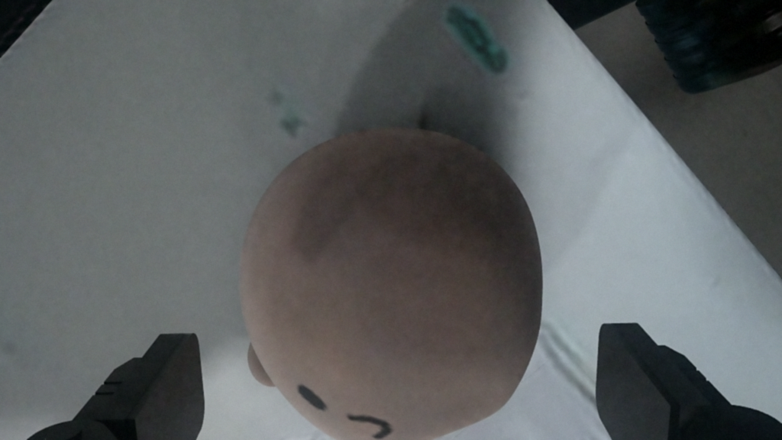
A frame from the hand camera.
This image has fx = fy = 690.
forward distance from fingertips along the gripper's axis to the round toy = 16 millimetres.
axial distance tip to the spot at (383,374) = 12 millimetres.
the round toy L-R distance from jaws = Right: 8 millimetres.
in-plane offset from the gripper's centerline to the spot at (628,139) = Right: 81 millimetres, then up: 36 millimetres.
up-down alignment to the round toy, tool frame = Up: 17 millimetres.
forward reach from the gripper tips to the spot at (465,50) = 95 millimetres.
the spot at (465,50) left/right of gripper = Right.
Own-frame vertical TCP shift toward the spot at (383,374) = Down.
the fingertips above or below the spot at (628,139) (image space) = Below.
